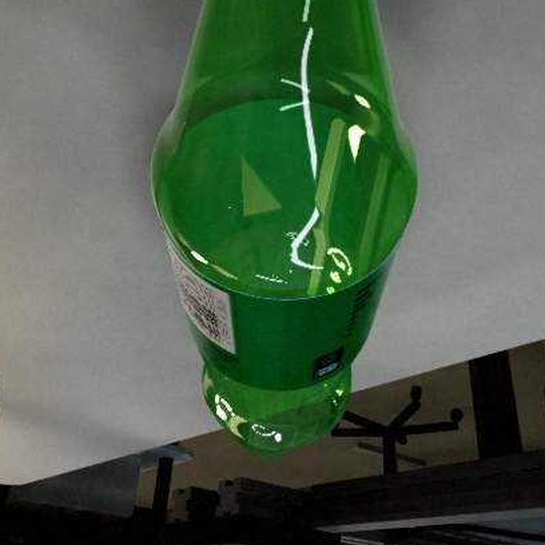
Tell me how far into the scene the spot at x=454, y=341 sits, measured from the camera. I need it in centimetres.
30.0 cm
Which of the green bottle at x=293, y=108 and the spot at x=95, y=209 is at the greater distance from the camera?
the spot at x=95, y=209
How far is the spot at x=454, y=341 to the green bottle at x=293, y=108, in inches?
8.9 in
